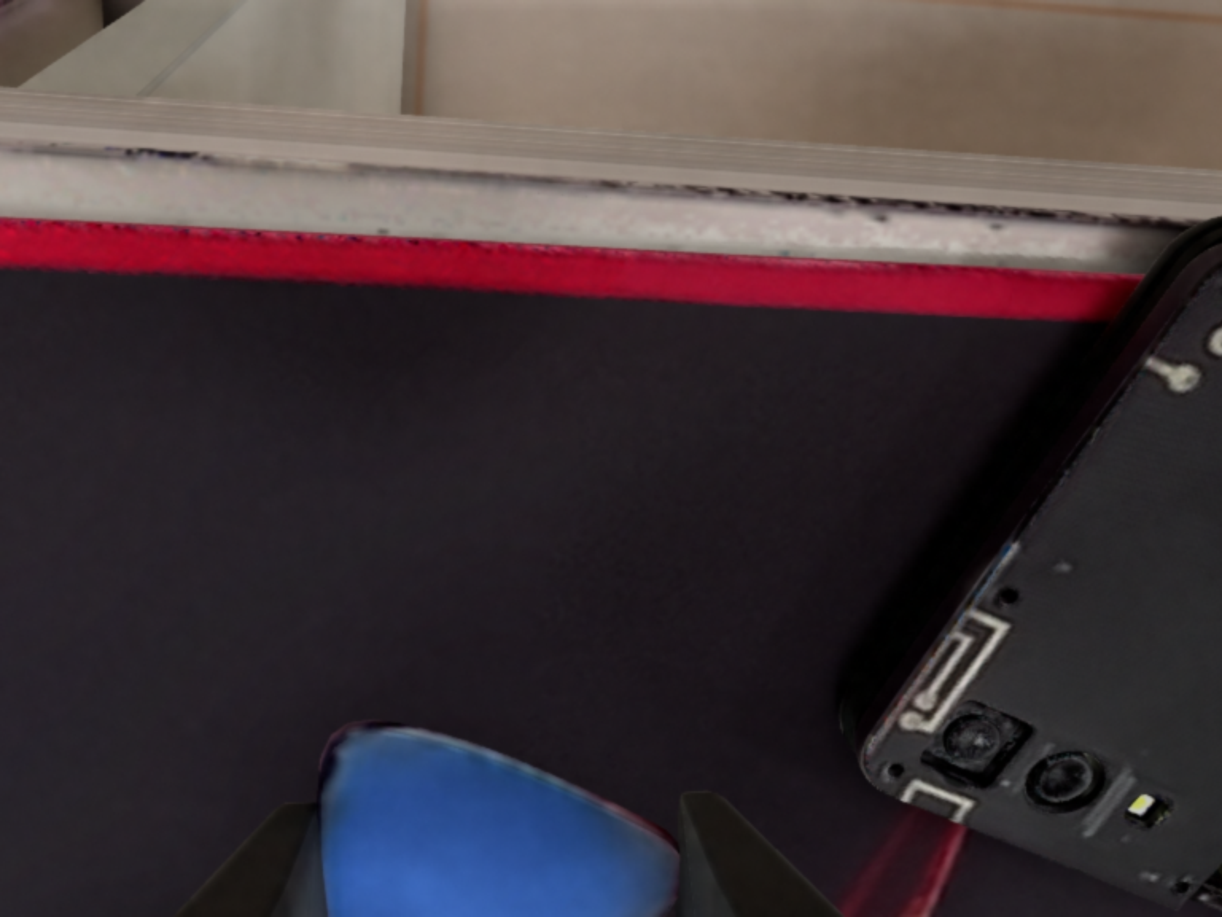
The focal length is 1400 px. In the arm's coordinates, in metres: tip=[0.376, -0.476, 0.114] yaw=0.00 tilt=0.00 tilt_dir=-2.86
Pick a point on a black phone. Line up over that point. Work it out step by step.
Black phone: pixel (1052, 421)
Spot straight below the gripper: (496, 540)
Gap right in the image ≈ 0.060 m
Gap up in the image ≈ 0.015 m
Image right, in the arm's axes = (cos(yaw), sin(yaw)) = (cos(0.00), sin(0.00)) = (1.000, 0.000)
Image up, in the arm's axes = (-sin(yaw), cos(yaw)) = (0.000, 1.000)
Move = gap right * image right + gap up * image up = 0.060 * (1.000, 0.000) + 0.015 * (0.000, 1.000) = (0.060, 0.015) m
Target = tip + move = (0.376, -0.476) + (0.060, 0.015) = (0.436, -0.461) m
Distance to move = sqrt(0.060^2 + 0.015^2) = 0.062 m
Lined up already (within 0.02 m)? 0.062 >= 0.02, so no
